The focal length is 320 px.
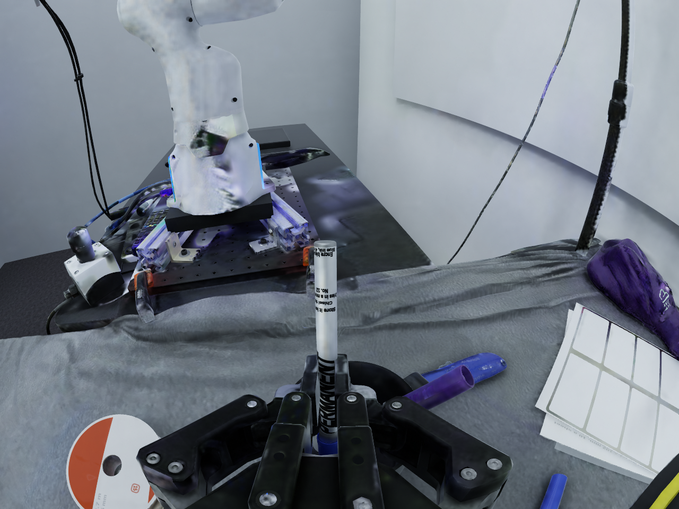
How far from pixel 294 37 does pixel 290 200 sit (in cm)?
155.1

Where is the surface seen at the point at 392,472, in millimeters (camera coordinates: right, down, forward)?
(18, 73, 89)

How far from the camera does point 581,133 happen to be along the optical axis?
506mm

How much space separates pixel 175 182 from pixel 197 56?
0.195m

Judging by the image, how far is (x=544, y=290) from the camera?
0.415 metres

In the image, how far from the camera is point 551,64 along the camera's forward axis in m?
0.523

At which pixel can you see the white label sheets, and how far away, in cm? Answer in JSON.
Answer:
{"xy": [589, 367], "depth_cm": 28.4}

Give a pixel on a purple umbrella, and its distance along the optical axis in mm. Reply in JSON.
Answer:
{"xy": [653, 308], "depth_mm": 309}

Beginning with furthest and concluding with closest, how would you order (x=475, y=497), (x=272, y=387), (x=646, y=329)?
(x=646, y=329) → (x=272, y=387) → (x=475, y=497)

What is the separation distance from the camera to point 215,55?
34.7 centimetres

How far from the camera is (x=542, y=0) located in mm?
468

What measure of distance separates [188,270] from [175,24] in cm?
35.0

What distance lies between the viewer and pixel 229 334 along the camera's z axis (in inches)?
13.35

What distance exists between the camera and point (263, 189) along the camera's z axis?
0.496m

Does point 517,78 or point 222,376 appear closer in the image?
point 222,376

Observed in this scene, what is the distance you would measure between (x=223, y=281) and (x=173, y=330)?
0.368 ft

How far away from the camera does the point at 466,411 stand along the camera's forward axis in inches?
10.51

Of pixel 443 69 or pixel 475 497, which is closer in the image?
pixel 475 497

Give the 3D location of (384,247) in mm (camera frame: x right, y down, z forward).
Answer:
(72, -11, 508)
